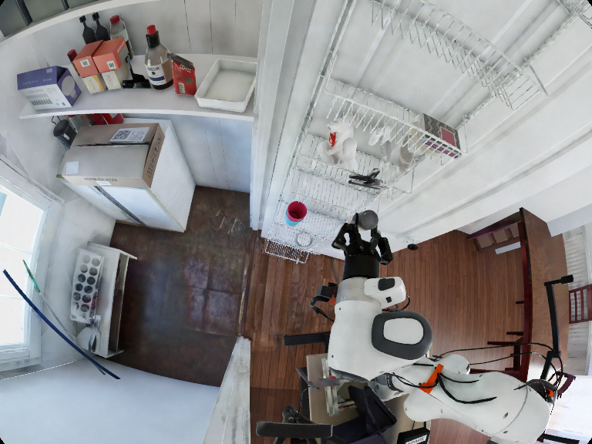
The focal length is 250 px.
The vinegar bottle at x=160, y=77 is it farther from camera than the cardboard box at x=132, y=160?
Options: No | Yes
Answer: No
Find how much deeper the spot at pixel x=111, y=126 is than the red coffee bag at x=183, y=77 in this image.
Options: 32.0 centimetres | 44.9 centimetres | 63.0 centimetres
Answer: 32.0 centimetres
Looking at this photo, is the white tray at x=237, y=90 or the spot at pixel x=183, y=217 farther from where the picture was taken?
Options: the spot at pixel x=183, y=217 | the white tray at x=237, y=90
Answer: the spot at pixel x=183, y=217
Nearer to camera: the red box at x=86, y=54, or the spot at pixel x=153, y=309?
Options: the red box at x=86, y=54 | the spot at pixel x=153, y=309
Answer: the red box at x=86, y=54
